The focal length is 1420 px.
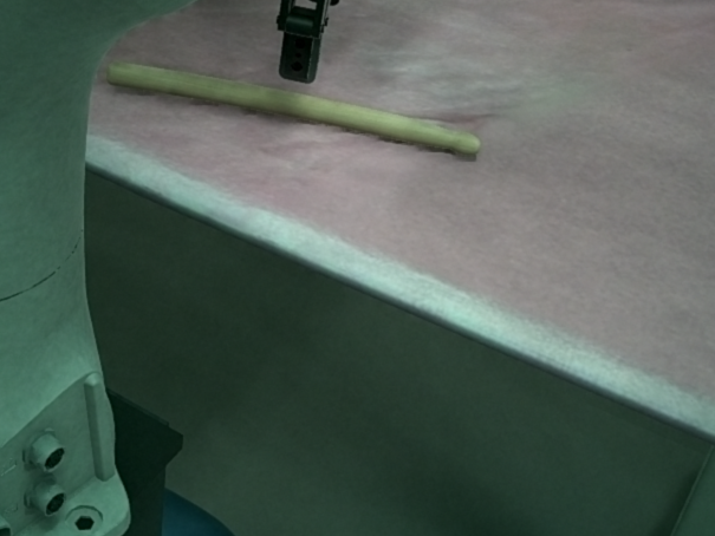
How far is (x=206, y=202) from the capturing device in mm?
839

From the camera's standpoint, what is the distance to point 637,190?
89.8 cm

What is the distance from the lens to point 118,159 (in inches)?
33.67

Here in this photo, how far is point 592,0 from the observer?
106.5cm

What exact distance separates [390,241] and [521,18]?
0.28 meters

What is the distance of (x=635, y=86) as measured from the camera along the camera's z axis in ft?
3.23

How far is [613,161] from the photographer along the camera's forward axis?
0.92m

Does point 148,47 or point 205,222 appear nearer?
point 205,222

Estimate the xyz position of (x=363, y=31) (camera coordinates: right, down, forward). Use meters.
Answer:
(0.004, -0.166, 0.993)

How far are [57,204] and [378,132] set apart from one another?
0.38 m

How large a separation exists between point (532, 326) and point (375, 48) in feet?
0.90

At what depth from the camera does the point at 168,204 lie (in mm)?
848

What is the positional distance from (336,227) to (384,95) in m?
0.14

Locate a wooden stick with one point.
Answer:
[352, 119]

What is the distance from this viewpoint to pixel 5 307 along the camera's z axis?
55.8cm

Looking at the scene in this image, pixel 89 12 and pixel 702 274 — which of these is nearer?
pixel 89 12

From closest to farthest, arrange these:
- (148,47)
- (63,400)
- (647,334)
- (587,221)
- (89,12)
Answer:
(89,12) → (63,400) → (647,334) → (587,221) → (148,47)

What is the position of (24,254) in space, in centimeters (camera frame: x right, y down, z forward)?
(-12.9, -0.5, 54.7)
